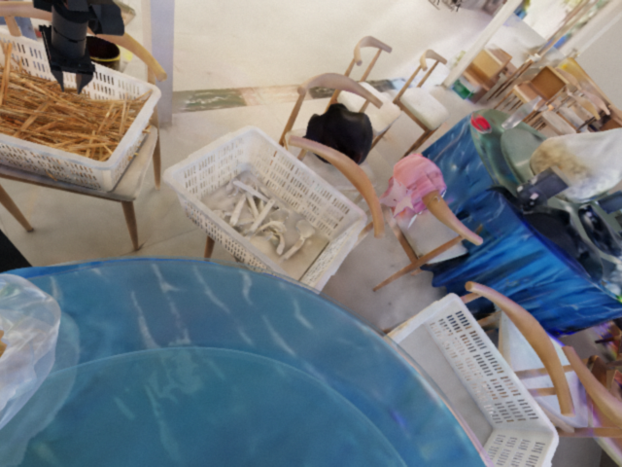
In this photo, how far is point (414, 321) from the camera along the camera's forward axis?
0.927 m

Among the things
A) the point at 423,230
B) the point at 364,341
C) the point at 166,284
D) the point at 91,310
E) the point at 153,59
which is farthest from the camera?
the point at 423,230

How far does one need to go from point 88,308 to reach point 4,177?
2.505 ft

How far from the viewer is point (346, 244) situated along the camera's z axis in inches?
37.49

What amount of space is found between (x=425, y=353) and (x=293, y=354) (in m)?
0.730

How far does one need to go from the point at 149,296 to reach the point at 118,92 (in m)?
0.838

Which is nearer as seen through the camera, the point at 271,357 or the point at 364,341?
the point at 271,357

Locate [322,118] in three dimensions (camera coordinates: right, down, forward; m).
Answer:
(0.052, -0.538, 1.344)

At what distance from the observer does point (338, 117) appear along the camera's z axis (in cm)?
134.9

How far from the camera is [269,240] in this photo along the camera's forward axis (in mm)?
1072

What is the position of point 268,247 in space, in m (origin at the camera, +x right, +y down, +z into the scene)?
(-0.154, 0.050, 1.056)

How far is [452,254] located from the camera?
1481 mm

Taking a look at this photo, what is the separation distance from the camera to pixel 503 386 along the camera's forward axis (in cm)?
101.0

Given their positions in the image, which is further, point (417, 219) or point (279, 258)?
point (417, 219)

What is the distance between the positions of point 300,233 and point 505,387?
91.1 centimetres

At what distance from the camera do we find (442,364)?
43.90 inches

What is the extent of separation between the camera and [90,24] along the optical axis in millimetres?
628
